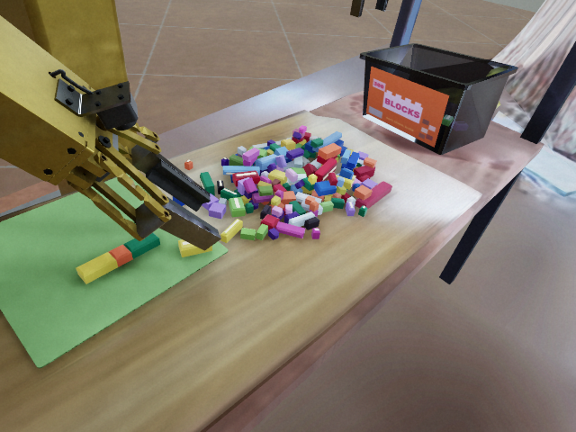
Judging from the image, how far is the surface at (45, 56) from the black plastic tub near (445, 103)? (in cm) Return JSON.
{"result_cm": 52.6}
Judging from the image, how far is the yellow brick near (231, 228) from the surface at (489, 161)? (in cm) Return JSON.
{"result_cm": 46.5}
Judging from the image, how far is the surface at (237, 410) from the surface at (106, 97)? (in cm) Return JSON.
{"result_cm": 25.2}
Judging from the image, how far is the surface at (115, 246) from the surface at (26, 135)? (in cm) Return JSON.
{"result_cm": 19.1}
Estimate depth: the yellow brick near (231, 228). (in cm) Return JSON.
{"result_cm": 43.1}
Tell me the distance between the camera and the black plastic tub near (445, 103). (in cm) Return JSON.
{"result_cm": 59.5}
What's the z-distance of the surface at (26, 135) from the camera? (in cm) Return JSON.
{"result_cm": 23.4}
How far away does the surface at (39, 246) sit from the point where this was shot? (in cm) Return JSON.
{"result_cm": 39.6}
